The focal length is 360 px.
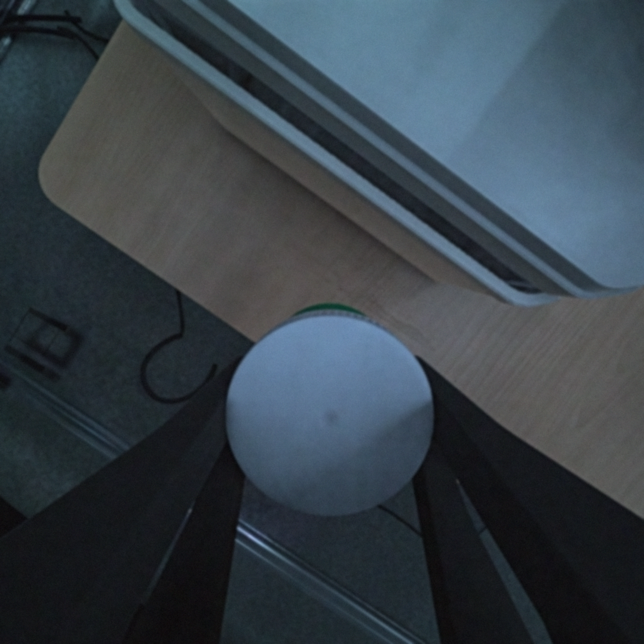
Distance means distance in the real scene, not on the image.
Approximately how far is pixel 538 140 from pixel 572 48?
0.028 metres

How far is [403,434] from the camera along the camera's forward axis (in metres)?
0.068

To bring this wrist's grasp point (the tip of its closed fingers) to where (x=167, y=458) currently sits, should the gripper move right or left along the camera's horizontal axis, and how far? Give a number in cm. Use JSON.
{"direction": "left", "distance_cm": 2.3}

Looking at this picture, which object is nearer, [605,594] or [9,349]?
[605,594]

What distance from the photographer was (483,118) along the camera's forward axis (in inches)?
4.36

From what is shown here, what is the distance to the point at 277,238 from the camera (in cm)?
28.1

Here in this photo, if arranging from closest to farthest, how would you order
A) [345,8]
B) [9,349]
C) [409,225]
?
[345,8]
[409,225]
[9,349]

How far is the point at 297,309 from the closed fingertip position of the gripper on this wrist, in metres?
0.197

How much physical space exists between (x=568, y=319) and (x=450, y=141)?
0.245m

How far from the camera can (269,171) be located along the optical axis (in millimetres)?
275

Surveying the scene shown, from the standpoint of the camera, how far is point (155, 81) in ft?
0.875

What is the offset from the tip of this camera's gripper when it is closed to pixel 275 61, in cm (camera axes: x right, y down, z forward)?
(-1.7, -10.1, 2.5)

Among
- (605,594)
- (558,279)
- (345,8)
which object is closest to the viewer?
(605,594)

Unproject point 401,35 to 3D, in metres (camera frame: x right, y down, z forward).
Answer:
(0.024, -0.087, 0.108)

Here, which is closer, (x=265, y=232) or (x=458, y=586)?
(x=458, y=586)

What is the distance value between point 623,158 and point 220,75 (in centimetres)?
14.9

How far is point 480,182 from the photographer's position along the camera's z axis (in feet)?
0.374

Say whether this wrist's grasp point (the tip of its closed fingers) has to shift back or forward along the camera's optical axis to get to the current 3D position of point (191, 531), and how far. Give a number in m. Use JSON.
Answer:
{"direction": "back", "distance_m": 0.022}

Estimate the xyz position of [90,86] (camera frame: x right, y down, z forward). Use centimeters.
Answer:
(-17.4, -17.7, 26.7)

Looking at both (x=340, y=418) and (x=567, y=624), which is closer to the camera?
(x=567, y=624)

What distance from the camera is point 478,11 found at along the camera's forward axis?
107 millimetres

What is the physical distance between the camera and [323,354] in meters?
0.067

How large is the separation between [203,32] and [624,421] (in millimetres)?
393

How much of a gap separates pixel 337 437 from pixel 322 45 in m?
0.114

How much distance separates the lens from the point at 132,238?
0.922 feet

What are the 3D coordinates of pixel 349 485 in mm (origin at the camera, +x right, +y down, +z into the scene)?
(5, 32, 70)

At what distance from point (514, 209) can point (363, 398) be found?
0.088m
